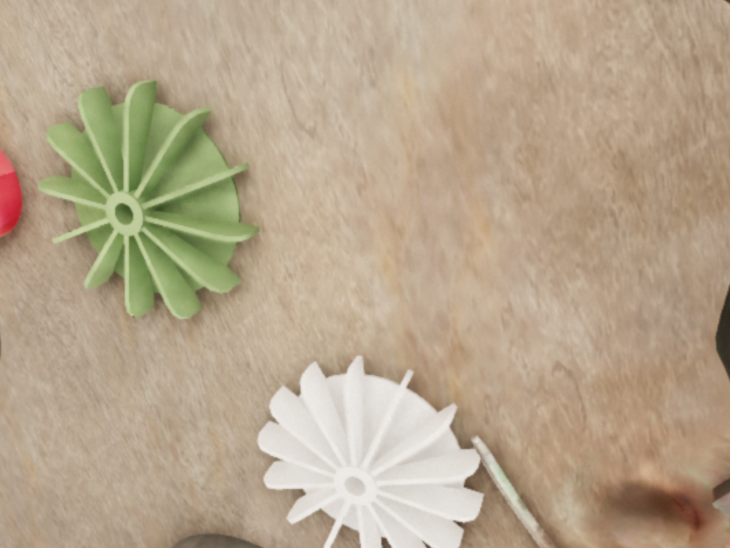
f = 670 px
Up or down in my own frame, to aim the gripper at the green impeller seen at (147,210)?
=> Down
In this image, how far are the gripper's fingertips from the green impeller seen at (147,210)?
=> 22.2 centimetres
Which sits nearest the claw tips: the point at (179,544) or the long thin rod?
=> The long thin rod
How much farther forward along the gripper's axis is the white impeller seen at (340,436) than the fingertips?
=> 16.2 centimetres
